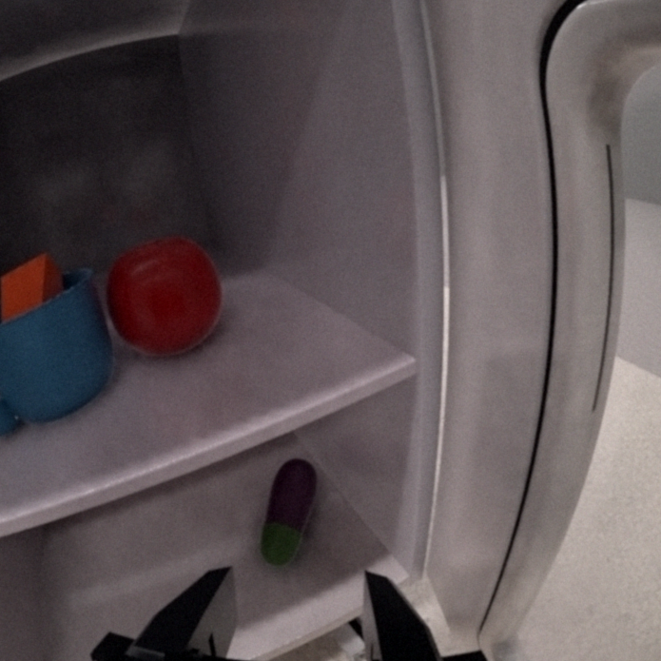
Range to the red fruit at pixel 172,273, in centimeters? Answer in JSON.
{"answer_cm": 11.7}
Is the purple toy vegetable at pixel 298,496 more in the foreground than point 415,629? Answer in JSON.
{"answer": false}
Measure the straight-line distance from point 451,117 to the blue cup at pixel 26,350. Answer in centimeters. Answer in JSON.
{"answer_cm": 13.7}
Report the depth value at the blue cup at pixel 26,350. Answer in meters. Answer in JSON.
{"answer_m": 0.087}
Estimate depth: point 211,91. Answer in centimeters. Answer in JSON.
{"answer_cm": 21.8}
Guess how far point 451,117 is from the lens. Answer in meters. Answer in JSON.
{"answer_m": 0.083}
